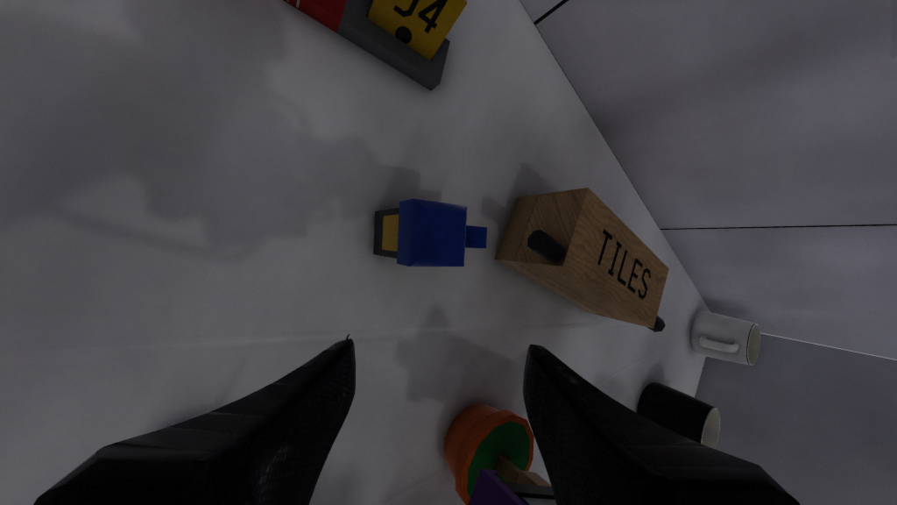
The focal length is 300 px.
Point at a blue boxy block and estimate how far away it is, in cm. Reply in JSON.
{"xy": [394, 236], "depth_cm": 21.4}
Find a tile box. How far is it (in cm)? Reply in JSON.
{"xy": [550, 256], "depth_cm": 25.0}
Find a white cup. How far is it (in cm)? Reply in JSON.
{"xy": [722, 339], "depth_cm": 58.8}
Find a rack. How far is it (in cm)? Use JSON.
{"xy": [361, 30], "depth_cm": 22.1}
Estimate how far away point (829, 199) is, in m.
0.35
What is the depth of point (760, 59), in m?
0.27
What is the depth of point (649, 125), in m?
0.38
